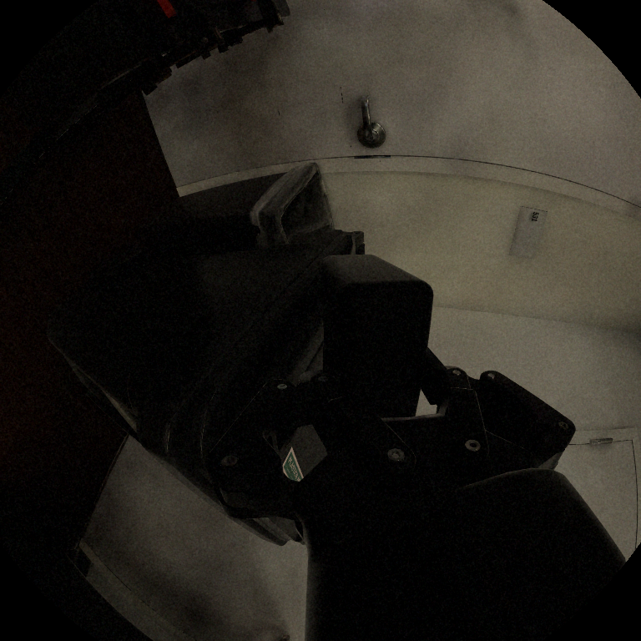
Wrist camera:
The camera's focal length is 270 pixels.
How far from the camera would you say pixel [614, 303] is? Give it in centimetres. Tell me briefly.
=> 70.4 centimeters or so.
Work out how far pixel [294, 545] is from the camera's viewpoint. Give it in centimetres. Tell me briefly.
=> Looks like 57.2 centimeters.
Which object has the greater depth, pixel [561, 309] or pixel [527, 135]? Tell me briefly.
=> Farther: pixel [561, 309]
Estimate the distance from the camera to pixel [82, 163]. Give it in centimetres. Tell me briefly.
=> 55.4 centimeters from the camera.
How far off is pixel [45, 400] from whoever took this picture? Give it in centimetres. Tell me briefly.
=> Estimated at 53.4 centimeters.
